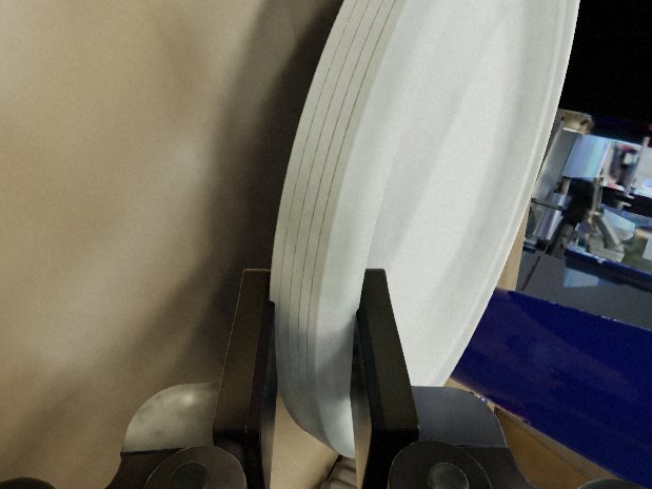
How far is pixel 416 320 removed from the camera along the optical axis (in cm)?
16.9

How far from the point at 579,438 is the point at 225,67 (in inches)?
10.39

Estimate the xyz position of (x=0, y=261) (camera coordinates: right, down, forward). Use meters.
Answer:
(-0.043, 0.002, 0.064)

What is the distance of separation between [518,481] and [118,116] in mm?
74

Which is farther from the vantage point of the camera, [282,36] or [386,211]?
[386,211]

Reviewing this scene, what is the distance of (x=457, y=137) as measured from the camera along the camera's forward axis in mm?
144

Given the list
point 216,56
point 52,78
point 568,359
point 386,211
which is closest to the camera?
point 52,78

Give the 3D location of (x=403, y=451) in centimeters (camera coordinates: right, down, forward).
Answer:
(1.0, 2.6, 6.1)

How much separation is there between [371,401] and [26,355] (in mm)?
51

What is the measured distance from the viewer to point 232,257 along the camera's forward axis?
10.6cm

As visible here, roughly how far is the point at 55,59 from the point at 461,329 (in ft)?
0.52

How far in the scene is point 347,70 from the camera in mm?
72

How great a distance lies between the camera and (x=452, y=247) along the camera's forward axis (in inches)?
7.05

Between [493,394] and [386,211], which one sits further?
[493,394]

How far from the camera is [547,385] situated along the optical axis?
26.2 centimetres

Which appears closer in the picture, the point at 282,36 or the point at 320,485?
the point at 282,36

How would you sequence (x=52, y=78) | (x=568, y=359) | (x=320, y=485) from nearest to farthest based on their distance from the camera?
(x=52, y=78) < (x=320, y=485) < (x=568, y=359)

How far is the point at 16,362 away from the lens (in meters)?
0.07

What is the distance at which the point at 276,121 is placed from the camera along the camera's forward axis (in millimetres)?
104

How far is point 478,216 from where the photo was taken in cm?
19.0

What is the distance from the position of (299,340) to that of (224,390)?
19 mm

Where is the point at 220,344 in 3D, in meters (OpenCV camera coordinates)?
(-0.024, 0.023, 0.113)
